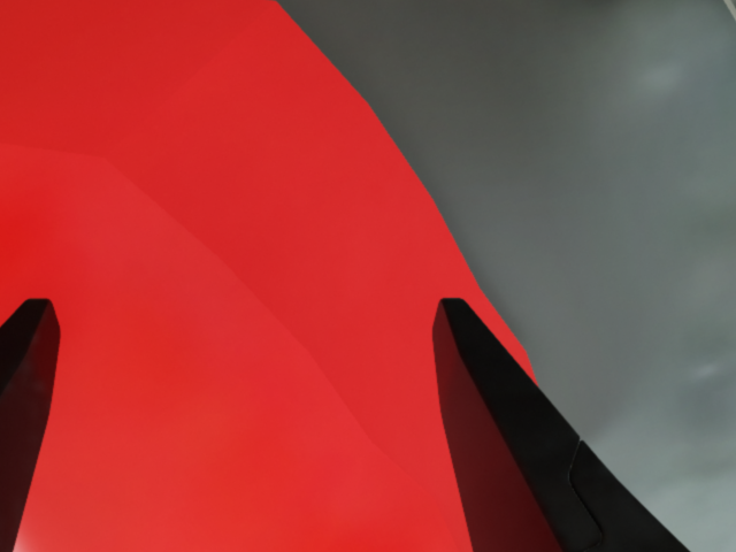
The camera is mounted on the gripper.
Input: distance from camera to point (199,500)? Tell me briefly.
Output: Approximately 170 mm.
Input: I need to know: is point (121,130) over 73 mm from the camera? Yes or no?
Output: yes
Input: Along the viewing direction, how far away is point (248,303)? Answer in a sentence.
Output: I'd say 155 mm.
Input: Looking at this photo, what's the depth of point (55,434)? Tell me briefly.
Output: 147 mm from the camera.
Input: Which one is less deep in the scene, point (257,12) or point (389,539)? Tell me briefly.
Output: Point (257,12), by the look of it.
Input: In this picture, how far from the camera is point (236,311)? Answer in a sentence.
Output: Point (236,311) sits about 154 mm away.
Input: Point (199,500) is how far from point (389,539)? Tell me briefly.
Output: About 58 mm, straight-line.
